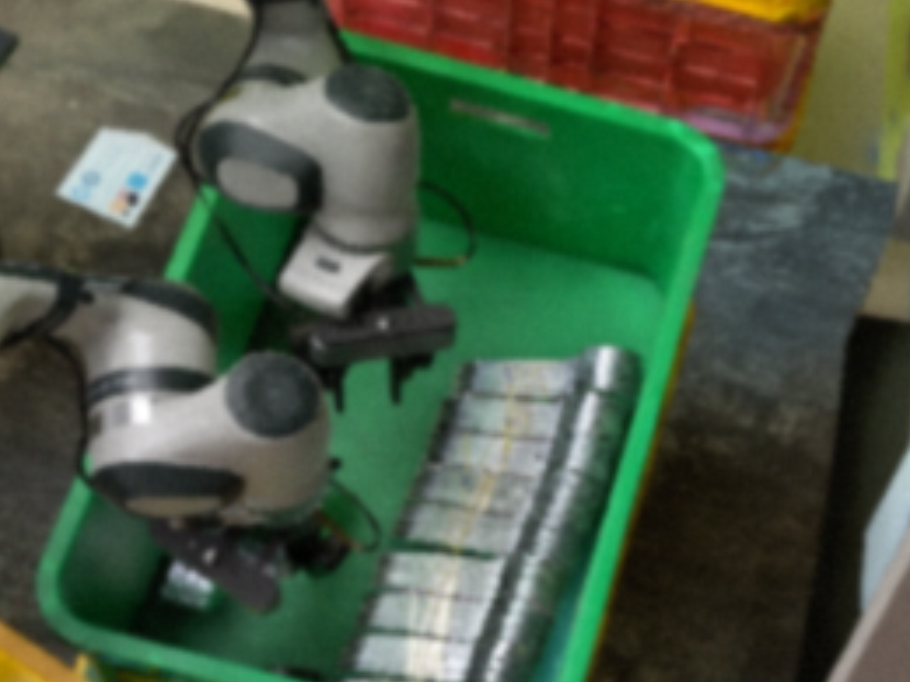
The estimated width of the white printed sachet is 0.3 feet.
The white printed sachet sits 8.1 feet from the camera.
